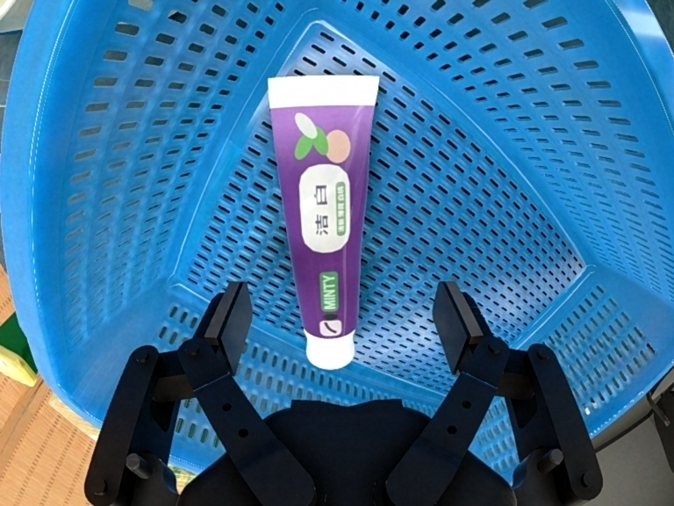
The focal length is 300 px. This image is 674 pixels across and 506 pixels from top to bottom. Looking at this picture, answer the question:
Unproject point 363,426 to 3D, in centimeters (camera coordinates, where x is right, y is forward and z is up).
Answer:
(0.7, 6.9, -4.5)

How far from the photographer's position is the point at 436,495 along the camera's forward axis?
4.5cm

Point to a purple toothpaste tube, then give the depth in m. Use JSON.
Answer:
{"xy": [321, 213], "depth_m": 0.138}

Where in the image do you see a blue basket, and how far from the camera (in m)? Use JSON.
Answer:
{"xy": [54, 61], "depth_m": 0.034}

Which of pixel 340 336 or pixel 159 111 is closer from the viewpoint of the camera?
pixel 159 111

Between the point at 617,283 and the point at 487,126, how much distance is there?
173mm

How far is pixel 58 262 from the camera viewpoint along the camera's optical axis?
7.1 cm

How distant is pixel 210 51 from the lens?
85mm

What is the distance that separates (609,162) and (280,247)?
0.173 m

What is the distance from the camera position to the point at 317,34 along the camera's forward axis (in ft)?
0.387

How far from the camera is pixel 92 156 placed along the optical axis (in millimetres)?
66

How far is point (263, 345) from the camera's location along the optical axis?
20.3 centimetres

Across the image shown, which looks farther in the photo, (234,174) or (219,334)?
(234,174)

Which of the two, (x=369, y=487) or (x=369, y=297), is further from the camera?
(x=369, y=297)

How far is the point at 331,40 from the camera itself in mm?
123

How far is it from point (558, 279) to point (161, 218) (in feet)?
0.919

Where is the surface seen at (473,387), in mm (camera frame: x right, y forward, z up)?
(37, 71, -37)

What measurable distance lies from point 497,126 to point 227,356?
16.2cm

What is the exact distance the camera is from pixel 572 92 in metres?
0.067
